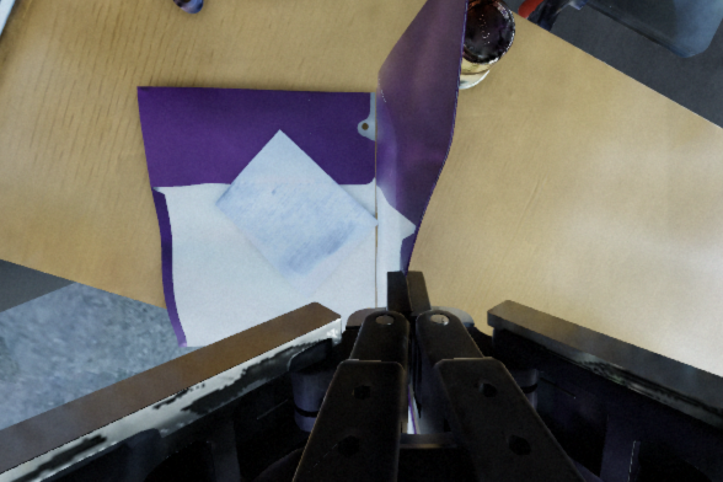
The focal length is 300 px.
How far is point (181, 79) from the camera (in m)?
0.31
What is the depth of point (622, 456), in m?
0.05
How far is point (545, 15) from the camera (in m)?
0.36
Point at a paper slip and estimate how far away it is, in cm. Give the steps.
Location: (277, 185)
Edges: (244, 167), (342, 260)
Apparent span = √((342 − 244)² + (260 − 167)²) = 135 px
Real span ≈ 14.6 cm
Distance from the camera = focal length × real span / apparent span = 300 × 14.6 / 135 = 32.4 cm
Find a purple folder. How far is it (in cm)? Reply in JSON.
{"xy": [191, 171], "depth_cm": 31.4}
